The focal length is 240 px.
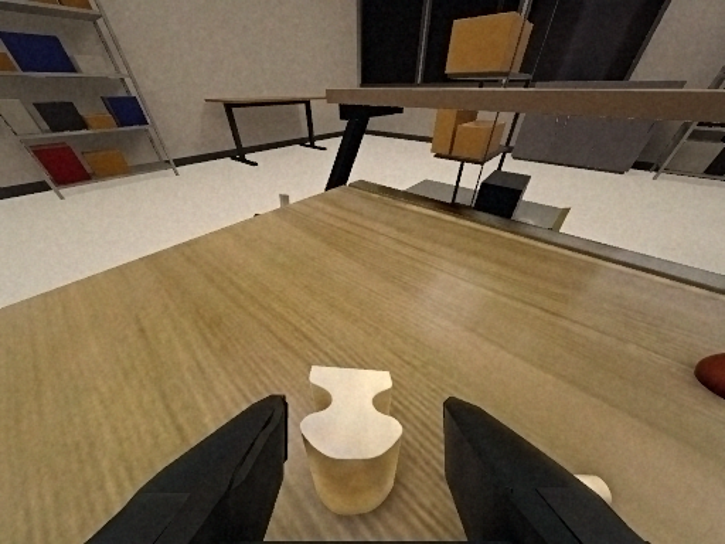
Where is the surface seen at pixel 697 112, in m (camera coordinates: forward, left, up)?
(0.155, -0.218, 0.104)

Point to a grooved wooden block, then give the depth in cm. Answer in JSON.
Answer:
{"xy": [334, 442], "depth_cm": 7.2}

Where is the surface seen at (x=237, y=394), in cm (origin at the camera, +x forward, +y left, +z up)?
(13.3, 7.0, -6.8)

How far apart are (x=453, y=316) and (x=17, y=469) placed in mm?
241

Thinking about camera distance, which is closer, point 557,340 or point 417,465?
point 417,465

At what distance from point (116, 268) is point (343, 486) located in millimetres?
279

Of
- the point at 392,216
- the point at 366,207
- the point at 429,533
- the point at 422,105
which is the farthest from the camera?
the point at 366,207

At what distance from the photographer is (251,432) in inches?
2.38

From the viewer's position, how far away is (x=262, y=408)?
7.3 centimetres

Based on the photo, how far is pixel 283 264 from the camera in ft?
0.756

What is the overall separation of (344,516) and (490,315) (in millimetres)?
148

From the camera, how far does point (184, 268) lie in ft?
0.739

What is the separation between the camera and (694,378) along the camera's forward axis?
140mm

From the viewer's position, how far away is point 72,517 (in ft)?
0.312

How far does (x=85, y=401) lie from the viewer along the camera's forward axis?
13.0 centimetres

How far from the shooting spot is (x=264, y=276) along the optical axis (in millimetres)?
215

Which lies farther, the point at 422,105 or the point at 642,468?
the point at 422,105

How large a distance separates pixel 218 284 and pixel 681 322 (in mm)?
360
